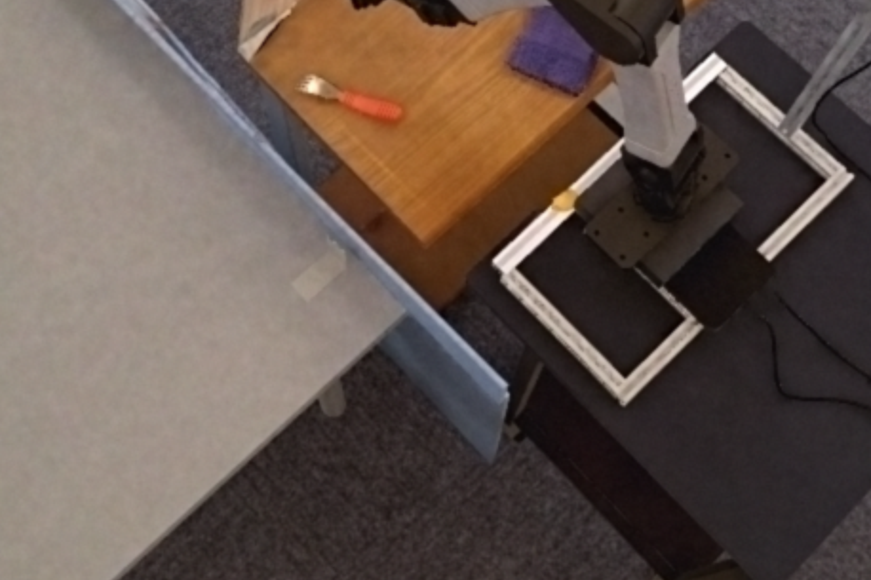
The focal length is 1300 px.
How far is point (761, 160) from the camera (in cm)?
162.2
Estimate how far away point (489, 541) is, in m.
2.095
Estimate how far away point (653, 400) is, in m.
1.512
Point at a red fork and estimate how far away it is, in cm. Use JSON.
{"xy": [328, 92], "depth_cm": 161.2}
